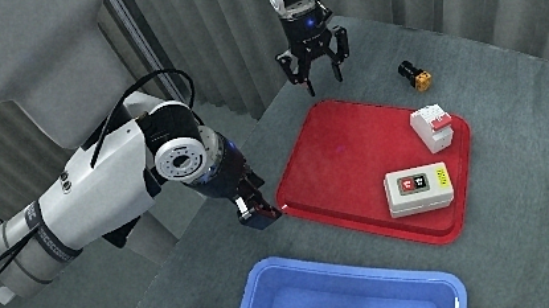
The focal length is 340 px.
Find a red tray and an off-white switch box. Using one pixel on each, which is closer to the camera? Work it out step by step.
Red tray: at (343, 156), depth ≈ 58.7 cm
Off-white switch box: at (423, 181), depth ≈ 46.6 cm
Depths: 46.6 < 58.7
Answer: off-white switch box
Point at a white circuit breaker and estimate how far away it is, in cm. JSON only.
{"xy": [433, 119], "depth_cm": 52.1}
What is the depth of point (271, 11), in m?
1.108
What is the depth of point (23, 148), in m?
1.175
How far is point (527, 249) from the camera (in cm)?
43.0
